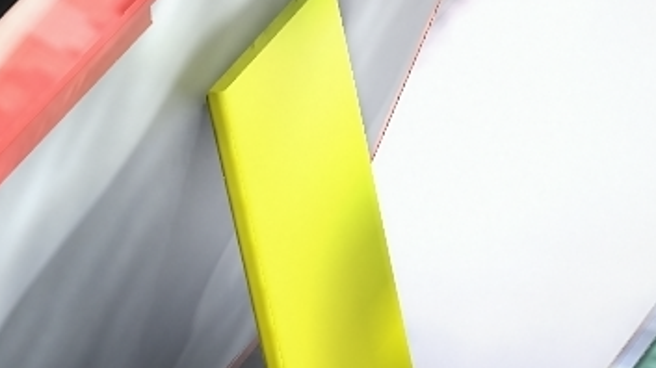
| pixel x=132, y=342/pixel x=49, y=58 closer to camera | pixel x=49, y=58 |
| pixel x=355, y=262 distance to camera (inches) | 25.5 |
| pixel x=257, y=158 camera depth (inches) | 24.6 |
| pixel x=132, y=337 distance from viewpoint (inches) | 25.9 |
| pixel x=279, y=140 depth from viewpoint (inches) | 24.8 |
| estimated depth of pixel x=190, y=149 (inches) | 24.7 |
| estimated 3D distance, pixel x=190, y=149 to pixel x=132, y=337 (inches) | 1.5 |
